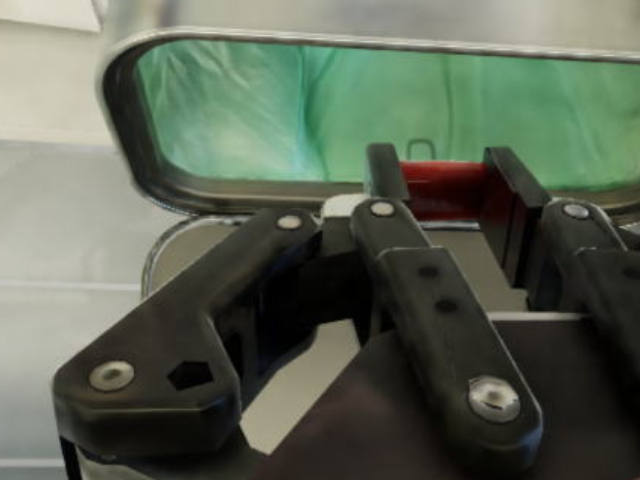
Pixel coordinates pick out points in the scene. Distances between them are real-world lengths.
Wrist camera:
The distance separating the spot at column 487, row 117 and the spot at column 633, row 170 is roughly 2.8 inches.
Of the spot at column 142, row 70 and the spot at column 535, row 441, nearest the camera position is the spot at column 535, row 441.
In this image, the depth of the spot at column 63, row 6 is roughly 17.5 inches.
